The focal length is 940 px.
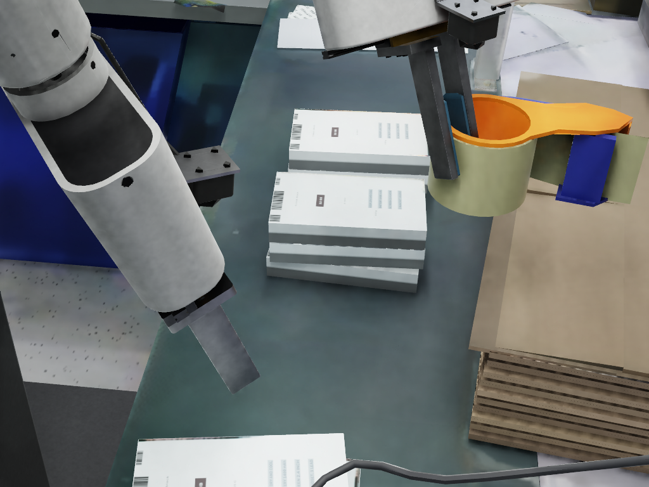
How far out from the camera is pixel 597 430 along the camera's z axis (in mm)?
755

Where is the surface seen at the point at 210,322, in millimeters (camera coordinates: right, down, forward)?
(-60, 41, 492)

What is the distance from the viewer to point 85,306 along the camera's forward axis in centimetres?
181.9

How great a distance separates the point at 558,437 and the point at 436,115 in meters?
0.304

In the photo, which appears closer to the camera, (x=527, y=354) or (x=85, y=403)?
(x=527, y=354)

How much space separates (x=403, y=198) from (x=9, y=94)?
0.563 meters

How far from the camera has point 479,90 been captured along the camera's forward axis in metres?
1.266

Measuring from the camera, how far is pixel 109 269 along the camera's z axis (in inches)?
75.11

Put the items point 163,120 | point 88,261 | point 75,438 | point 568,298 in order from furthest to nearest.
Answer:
point 88,261 > point 163,120 > point 75,438 > point 568,298

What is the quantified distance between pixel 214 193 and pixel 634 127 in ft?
2.039

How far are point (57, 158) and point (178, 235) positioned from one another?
6.2cm

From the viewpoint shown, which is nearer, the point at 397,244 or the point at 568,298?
the point at 568,298

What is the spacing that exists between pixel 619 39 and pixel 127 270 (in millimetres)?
1143

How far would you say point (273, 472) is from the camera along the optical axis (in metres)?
0.675

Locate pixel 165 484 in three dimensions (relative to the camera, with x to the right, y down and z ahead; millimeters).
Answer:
(-113, 171, 665)

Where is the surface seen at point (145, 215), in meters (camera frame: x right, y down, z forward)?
(-0.077, -0.012, 0.402)

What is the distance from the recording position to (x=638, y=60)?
4.394ft

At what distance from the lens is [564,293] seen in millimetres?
780

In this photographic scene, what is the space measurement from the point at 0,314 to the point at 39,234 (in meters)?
1.050

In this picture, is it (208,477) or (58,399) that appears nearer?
(208,477)

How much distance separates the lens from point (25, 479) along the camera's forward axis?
0.963 metres

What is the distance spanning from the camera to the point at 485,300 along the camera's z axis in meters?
0.774

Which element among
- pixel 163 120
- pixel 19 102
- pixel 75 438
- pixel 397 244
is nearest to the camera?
pixel 19 102
